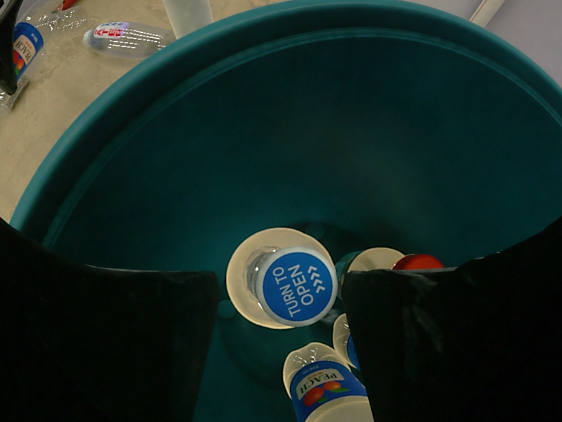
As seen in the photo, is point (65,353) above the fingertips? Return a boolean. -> False.
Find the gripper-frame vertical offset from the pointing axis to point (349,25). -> Move the gripper 0.077 metres up.
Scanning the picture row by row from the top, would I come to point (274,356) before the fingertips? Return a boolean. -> False.
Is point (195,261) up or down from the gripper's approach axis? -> Move down.
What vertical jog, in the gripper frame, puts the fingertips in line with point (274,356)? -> That's 0.217 metres down, gripper frame.
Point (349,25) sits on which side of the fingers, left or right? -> Should be right.
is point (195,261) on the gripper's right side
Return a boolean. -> false
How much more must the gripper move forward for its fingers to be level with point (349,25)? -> It's 0.007 metres.
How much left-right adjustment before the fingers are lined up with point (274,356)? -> Close to 0.006 metres to the left.
